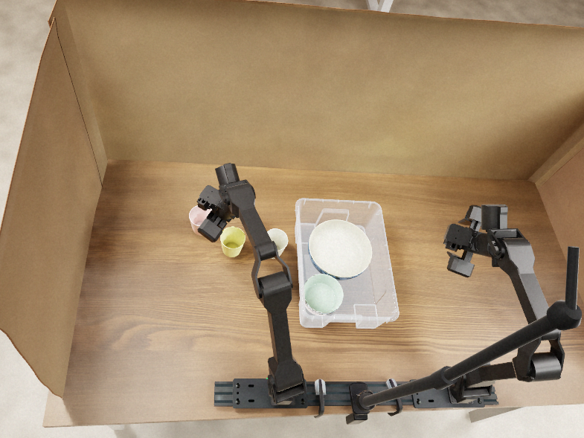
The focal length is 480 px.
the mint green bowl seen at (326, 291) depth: 5 feet.
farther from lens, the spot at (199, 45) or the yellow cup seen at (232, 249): The yellow cup seen at (232, 249).
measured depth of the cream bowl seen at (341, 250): 5 feet.
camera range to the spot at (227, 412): 4 feet.
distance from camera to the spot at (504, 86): 5 feet.
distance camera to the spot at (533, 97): 5 feet.
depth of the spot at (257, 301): 5 feet.
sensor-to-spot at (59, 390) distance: 4 feet.
